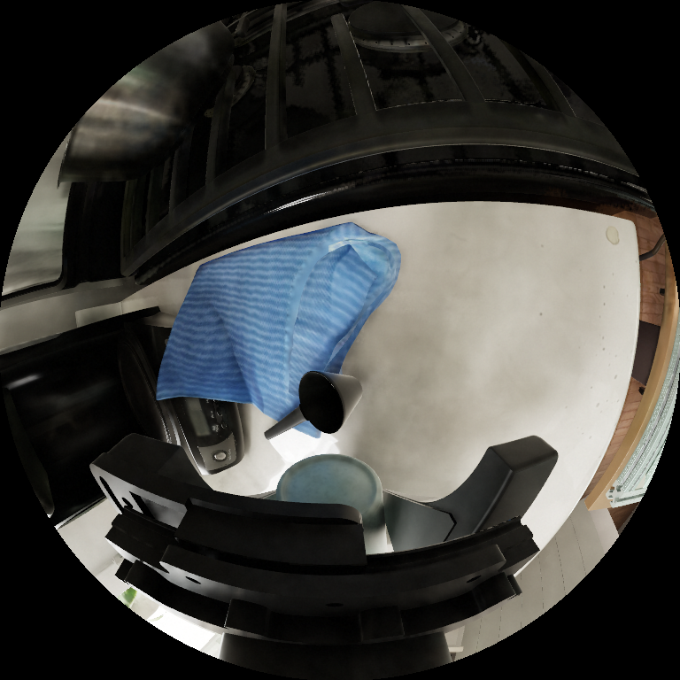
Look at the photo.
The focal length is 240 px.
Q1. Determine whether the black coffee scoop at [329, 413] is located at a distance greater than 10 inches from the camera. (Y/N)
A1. N

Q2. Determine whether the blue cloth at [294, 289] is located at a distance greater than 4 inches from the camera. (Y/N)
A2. Y

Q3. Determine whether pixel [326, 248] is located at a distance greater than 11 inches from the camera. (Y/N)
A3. N

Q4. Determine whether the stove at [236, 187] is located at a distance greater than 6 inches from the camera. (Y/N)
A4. N

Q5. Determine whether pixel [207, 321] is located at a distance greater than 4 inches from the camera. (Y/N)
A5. Y

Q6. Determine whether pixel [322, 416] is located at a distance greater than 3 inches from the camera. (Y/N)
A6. Y

